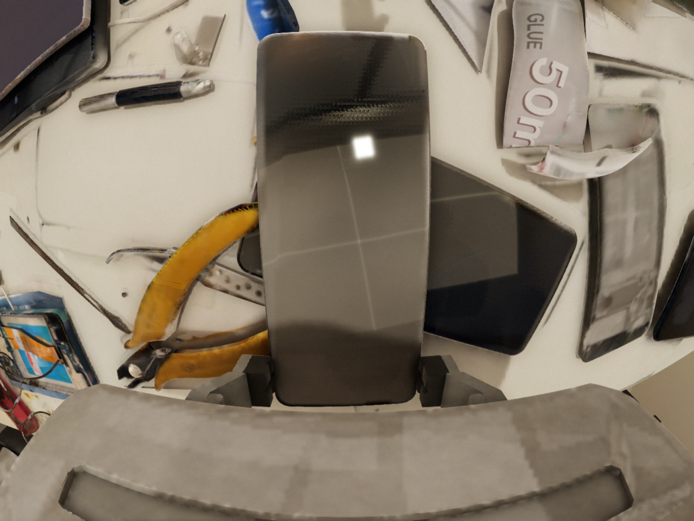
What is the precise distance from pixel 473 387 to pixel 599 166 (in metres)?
0.10

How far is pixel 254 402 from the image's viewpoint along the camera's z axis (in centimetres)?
12.4

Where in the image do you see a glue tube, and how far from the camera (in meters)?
[546,46], 0.092 meters

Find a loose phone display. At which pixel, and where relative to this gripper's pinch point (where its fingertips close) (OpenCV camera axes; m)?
[352,251], offset (0.002, -0.053, -0.018)

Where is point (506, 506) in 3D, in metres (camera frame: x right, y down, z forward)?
(0.037, 0.056, 0.052)

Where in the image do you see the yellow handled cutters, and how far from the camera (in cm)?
[152,310], 14.2 cm

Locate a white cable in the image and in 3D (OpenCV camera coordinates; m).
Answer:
[159, 13], at (-0.093, -0.122, 0.107)

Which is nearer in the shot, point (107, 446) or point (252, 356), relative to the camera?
point (107, 446)

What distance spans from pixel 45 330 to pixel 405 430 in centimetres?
24.8

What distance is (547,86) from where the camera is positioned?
103 millimetres

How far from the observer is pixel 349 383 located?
0.14 m

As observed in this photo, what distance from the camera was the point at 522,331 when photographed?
14.9 cm

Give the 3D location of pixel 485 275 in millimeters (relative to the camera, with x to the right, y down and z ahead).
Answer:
(64, 7, 140)

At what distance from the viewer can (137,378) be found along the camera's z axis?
166mm

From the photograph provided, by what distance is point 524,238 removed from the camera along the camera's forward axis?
5.29 inches

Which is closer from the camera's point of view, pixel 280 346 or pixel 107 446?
pixel 107 446

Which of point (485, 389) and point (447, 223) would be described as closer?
point (485, 389)

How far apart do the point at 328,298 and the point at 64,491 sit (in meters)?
0.11

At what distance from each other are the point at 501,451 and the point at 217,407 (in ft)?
0.27

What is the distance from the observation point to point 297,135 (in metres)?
0.11

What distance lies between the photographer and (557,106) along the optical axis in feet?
0.36
